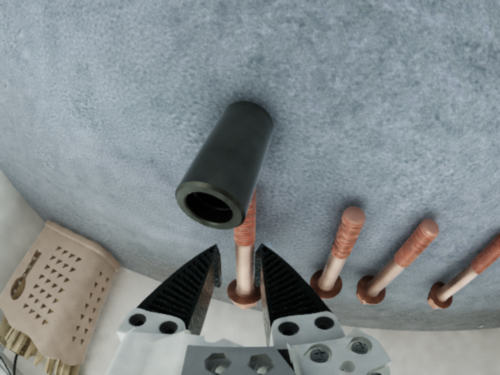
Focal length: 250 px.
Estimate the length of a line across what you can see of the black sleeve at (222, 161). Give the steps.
Real size: about 1.7 cm
Opposite edges: (196, 153), (259, 174)
Size in pixels = sqrt((259 - 196)^2 + (174 - 153)^2) = 66 px
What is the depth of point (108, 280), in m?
0.264
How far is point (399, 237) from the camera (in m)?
0.106
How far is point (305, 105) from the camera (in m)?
0.072
